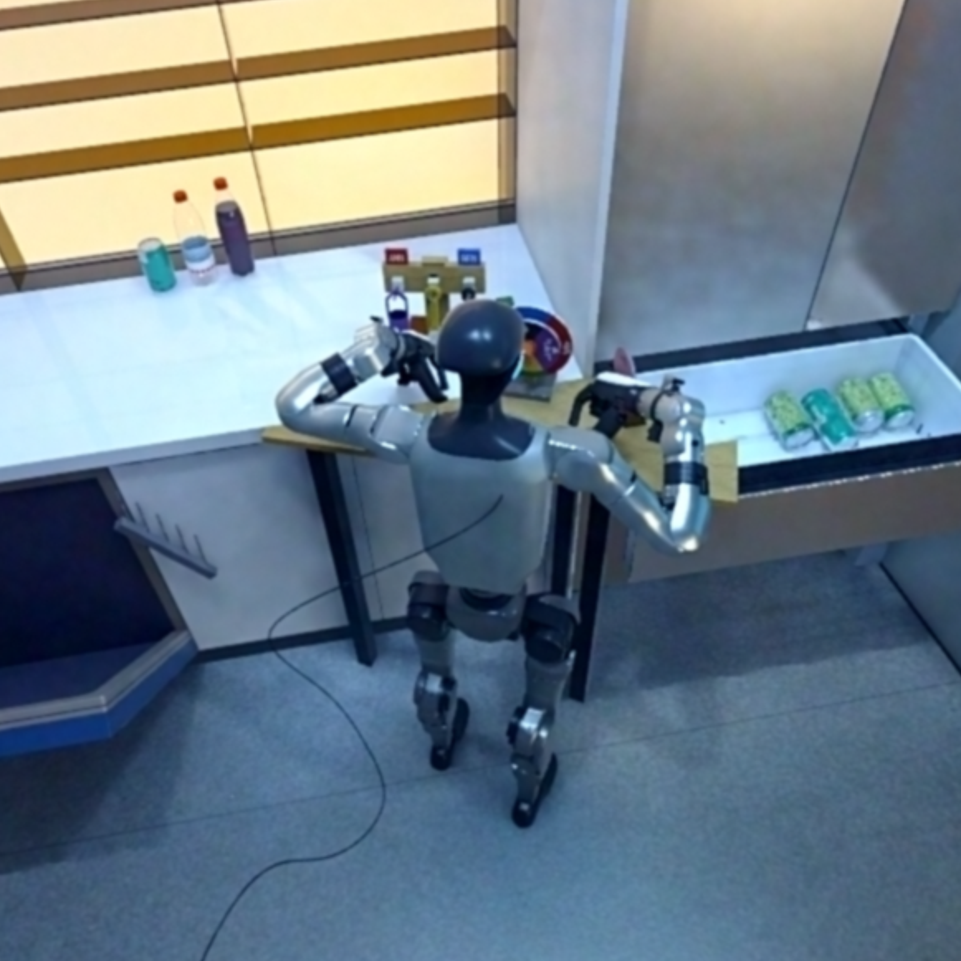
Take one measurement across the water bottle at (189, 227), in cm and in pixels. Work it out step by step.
Actual span ≈ 22.5 cm
Opposite edges: (178, 190), (207, 286)
Apparent span = sqrt((207 - 178)^2 + (286 - 190)^2) = 100 px
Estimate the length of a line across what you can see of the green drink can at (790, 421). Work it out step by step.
Actual span ≈ 12.7 cm
Opposite edges: (774, 393), (803, 444)
Apparent span = sqrt((803 - 774)^2 + (444 - 393)^2) = 59 px
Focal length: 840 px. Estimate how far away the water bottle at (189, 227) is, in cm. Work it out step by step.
Distance from the camera = focal length * actual span / apparent span = 840 * 22.5 / 100 = 189.0 cm
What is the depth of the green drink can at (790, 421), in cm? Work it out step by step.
Distance from the camera = focal length * actual span / apparent span = 840 * 12.7 / 59 = 180.8 cm
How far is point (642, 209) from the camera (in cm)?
151.3
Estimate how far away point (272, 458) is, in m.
1.735
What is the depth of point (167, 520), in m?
1.817
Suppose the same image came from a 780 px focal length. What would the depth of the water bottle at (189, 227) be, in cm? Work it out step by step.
Distance from the camera = focal length * actual span / apparent span = 780 * 22.5 / 100 = 175.5 cm
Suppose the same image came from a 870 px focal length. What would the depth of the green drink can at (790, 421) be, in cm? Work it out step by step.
Distance from the camera = focal length * actual span / apparent span = 870 * 12.7 / 59 = 187.3 cm
